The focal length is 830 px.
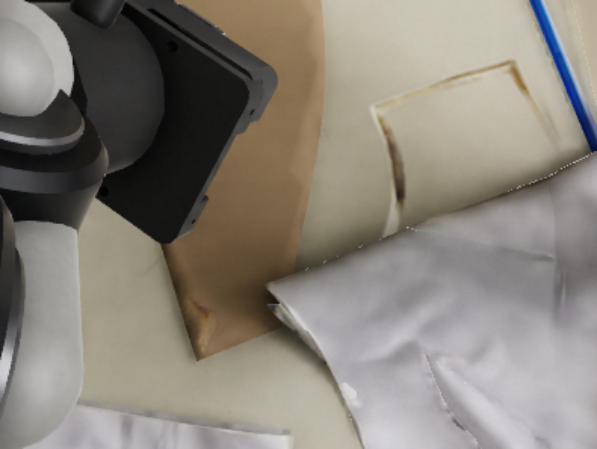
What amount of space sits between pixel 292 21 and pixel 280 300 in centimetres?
14.5

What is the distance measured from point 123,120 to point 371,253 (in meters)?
0.133

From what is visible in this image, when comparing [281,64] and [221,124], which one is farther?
[281,64]

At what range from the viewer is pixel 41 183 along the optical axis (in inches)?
6.41

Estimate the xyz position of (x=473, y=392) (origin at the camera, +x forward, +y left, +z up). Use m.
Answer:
(0.337, -0.071, -0.068)

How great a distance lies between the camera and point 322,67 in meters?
0.394

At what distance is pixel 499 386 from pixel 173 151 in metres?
0.165

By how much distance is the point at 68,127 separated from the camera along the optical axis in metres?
0.176

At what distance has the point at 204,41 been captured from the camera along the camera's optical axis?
27.7cm

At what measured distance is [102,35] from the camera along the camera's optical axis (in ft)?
0.806

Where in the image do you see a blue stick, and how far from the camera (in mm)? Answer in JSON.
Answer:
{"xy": [581, 106], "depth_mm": 396}

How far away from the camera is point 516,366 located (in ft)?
1.112

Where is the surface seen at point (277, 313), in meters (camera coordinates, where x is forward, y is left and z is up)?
(0.336, 0.009, -0.036)

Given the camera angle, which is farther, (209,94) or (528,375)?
(528,375)

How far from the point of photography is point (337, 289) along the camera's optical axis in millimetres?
337

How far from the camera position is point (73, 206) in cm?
17.3

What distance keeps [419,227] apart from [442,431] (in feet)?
0.274

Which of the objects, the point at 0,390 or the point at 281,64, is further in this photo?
the point at 281,64
